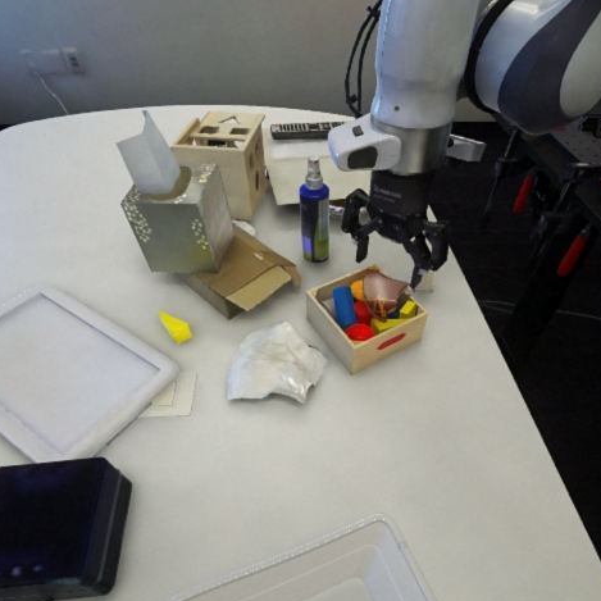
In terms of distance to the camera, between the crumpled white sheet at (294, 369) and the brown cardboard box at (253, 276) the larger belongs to the brown cardboard box.
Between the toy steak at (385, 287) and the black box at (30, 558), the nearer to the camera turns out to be the black box.
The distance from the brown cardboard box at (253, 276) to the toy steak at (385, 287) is 21.0 cm.
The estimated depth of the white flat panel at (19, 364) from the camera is 61.9 cm.
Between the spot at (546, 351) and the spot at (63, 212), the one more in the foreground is the spot at (63, 212).
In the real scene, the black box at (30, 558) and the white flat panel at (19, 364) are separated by 32.5 cm, point to point.
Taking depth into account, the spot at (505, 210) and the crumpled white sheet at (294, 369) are 211.2 cm apart.
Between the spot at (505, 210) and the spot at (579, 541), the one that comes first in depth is the spot at (579, 541).
